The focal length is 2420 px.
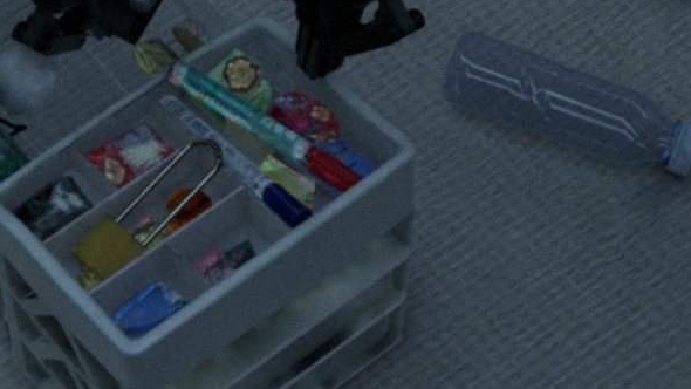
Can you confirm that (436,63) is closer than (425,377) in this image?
No

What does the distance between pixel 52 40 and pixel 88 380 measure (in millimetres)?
208

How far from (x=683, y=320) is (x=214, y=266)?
377 millimetres

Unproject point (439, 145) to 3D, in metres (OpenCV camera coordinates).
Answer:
(0.066, -0.034, 1.702)

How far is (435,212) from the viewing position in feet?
5.497

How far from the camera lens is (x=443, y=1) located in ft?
5.777

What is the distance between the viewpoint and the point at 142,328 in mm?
1391

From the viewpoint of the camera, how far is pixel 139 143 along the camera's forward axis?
1.467 metres

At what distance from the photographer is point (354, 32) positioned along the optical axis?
4.608 feet

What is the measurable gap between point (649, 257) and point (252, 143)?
0.339 meters

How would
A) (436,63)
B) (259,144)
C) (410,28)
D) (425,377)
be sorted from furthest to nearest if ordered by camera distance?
(436,63) > (425,377) > (259,144) > (410,28)

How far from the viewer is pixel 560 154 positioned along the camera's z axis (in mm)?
1702

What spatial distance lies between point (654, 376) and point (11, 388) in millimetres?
427

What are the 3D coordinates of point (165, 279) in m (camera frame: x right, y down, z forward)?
(-0.106, 0.050, 1.434)

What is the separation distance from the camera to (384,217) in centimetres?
144.5

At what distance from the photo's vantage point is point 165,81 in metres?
1.477

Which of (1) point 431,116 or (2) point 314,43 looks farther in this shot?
(1) point 431,116
